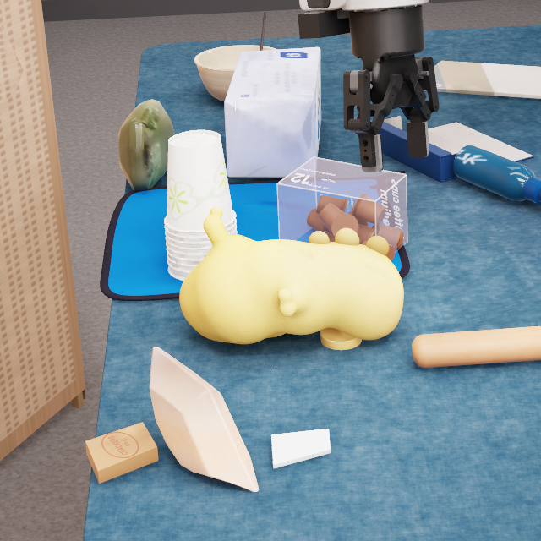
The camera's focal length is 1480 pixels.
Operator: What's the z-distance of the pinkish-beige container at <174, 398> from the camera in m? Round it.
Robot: ~1.2 m.
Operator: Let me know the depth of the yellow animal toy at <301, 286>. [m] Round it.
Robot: ~1.3 m.
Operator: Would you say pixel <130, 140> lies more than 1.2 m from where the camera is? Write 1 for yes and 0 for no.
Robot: 1
